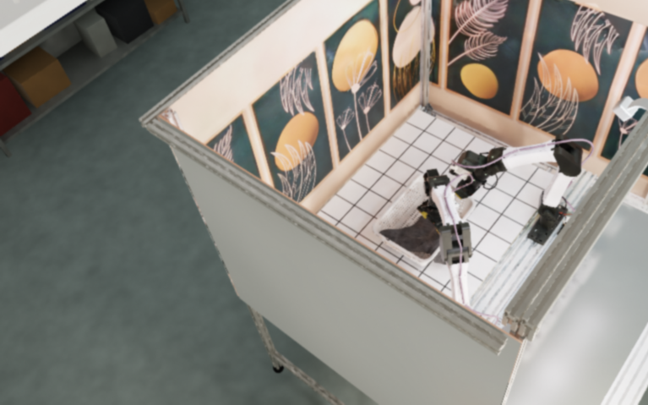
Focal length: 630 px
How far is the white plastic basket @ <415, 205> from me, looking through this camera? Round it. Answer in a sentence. It's roughly 2.5 m from the lens.
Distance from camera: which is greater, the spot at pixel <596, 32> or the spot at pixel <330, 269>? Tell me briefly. the spot at pixel <596, 32>
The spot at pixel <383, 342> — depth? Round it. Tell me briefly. About 1.7 m.
